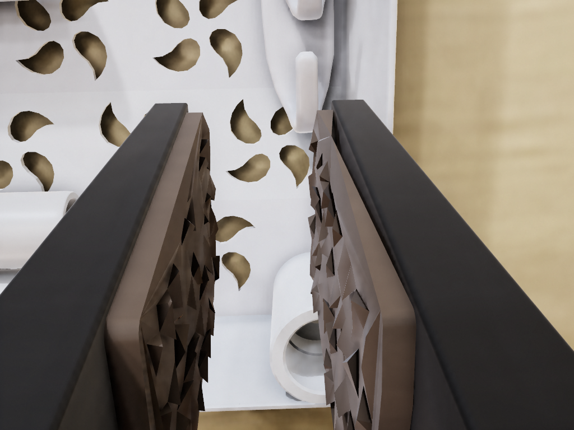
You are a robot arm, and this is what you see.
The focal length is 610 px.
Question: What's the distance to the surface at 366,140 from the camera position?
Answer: About 6.1 centimeters from the camera.

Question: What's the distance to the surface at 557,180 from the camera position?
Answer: About 14.9 centimeters from the camera.

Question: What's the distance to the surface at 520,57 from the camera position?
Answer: About 14.0 centimeters from the camera.

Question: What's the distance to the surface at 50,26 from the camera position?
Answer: About 12.8 centimeters from the camera.

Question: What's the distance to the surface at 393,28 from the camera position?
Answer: About 10.0 centimeters from the camera.

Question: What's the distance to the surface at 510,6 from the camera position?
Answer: About 13.6 centimeters from the camera.

